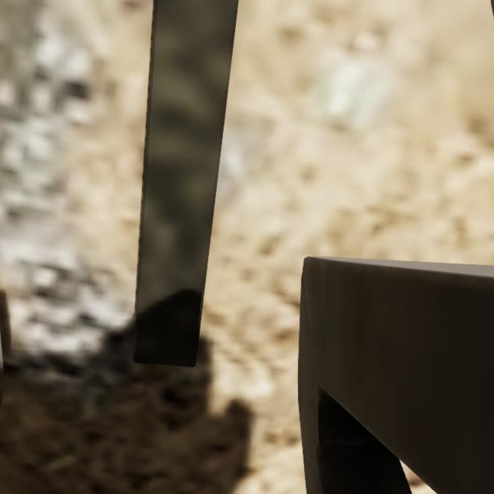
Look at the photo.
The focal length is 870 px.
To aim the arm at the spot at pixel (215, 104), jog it 6 mm to the right and 11 mm up.
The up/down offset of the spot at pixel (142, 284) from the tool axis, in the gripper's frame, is 20 mm down.
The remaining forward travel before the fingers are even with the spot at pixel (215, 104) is 45 mm.
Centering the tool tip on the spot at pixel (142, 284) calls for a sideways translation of 5 mm to the left.
